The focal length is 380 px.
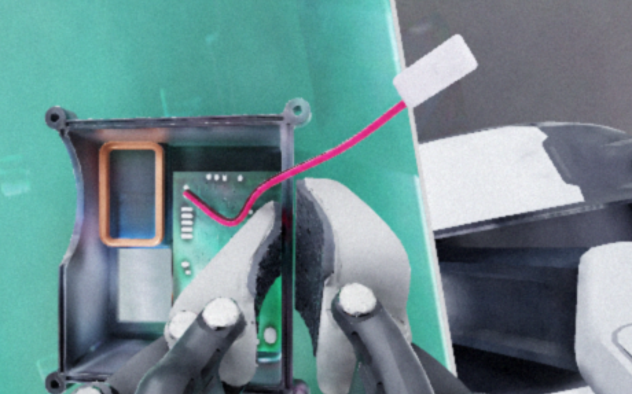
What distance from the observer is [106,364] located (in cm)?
12.7

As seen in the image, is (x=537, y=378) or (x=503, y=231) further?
(x=503, y=231)

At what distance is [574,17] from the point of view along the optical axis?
1.069m

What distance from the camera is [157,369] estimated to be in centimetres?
6.4

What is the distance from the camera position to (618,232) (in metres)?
0.827

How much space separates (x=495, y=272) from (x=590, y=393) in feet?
0.871

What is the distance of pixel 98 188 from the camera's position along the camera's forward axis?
142 mm

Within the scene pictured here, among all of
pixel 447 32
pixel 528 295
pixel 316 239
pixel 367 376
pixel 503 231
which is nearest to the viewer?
pixel 367 376

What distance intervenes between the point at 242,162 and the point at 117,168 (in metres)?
0.050

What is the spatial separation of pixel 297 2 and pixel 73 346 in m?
0.185

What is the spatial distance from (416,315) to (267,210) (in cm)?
12.8

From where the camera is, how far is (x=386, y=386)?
66mm

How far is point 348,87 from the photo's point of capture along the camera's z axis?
200 mm

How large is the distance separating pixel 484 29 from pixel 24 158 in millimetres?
1121

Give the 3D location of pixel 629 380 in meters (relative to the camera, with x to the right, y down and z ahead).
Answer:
(0.208, 0.124, 0.271)

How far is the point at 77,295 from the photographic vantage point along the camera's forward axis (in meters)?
0.127

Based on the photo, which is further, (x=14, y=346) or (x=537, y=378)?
(x=537, y=378)

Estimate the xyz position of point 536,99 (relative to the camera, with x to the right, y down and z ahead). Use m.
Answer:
(0.572, -0.254, 1.061)

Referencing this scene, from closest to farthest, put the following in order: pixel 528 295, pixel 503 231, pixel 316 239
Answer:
pixel 316 239, pixel 528 295, pixel 503 231

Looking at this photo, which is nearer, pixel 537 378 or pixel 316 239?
pixel 316 239

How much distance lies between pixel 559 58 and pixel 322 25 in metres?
1.106

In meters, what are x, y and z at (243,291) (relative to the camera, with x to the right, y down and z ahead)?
(-0.018, 0.024, 0.093)

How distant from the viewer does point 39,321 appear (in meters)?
0.184
